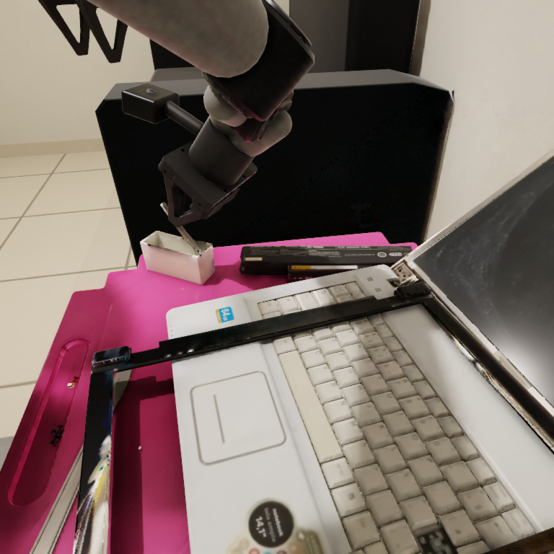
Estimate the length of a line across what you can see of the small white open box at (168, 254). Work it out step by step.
Real span ≈ 9.2 cm
Endpoints: (142, 249), (214, 265)
Span in the image = √((214 - 142)² + (265 - 249)²) = 74 px
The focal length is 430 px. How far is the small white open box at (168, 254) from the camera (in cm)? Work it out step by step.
Distance = focal length × real span / span in the image = 430 × 9.2 / 74 = 53.5 cm
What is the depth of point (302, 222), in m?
1.199
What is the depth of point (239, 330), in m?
0.401
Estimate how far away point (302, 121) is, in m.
1.029
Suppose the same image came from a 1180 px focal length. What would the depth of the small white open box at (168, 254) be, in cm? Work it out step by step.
Distance = focal length × real span / span in the image = 1180 × 9.2 / 74 = 146.7 cm
